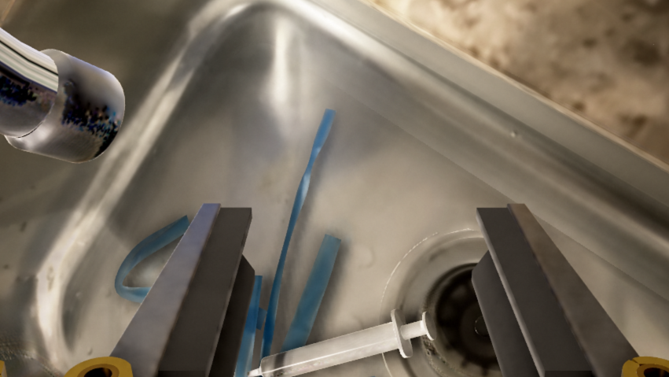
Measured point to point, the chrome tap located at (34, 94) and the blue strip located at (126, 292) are 40.8 centimeters apart.
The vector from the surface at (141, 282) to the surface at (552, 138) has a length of 29.9 centimeters.
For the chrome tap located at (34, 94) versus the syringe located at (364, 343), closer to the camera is the chrome tap.
